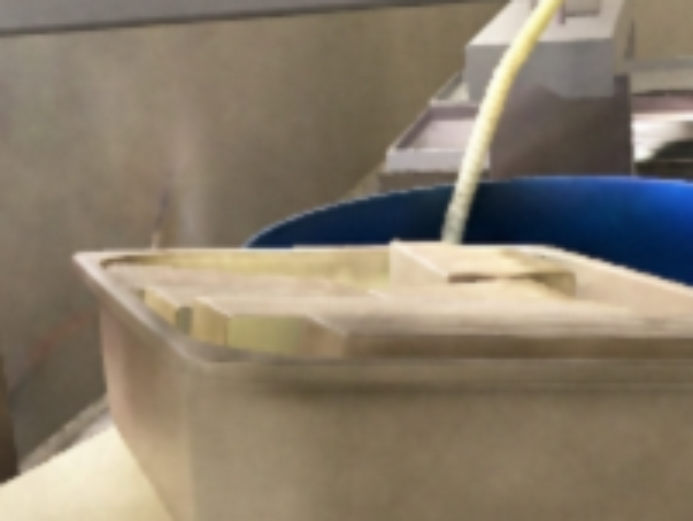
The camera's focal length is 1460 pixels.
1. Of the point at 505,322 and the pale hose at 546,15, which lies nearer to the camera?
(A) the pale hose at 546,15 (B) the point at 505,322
(B) the point at 505,322
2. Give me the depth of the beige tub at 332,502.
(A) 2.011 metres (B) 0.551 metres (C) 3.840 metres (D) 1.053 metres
(B) 0.551 metres
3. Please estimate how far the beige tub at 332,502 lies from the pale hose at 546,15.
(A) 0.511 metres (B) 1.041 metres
(B) 1.041 metres
